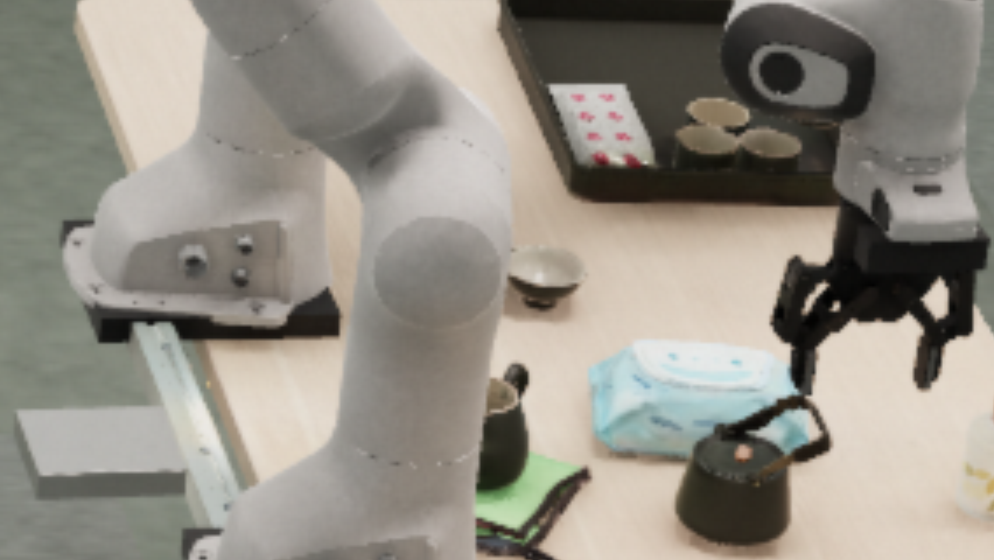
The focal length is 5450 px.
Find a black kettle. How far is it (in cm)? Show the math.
Position in the image: (726, 498)
Edges: (700, 438), (790, 487)
Size in pixels = sqrt((790 - 700)^2 + (487 - 438)^2) = 102 px
Physical size: about 8.6 cm
Distance = focal length * physical size / size in pixels = 5450 * 8.6 / 102 = 459.5 cm
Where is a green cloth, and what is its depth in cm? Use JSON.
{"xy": [519, 516], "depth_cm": 432.2}
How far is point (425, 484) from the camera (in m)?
4.082
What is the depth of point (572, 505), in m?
4.373
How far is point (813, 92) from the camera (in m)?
3.788
